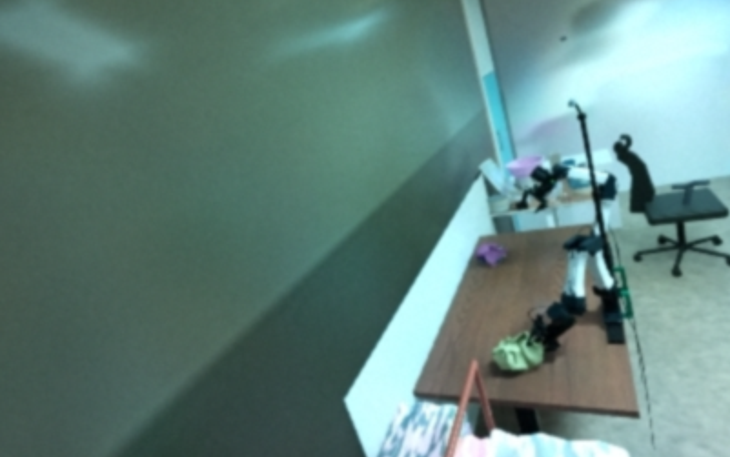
**Question:** Depth to the surface at (485, 268), please. [m] Number only.
**Answer:** 2.59

**Question:** What's the camera depth reading for the light green cloth at (516, 346), in m? Number only.
**Answer:** 1.69

**Question:** Given the surface at (301, 121) and the surface at (39, 117), return the one farther from the camera.
**Answer:** surface at (301, 121)

**Question:** From the surface at (301, 121), how far is the surface at (284, 359), in m? Number only.
**Answer:** 0.75

**Question:** Give me the depth of the surface at (297, 102). [m] Number only.
**Answer:** 1.33

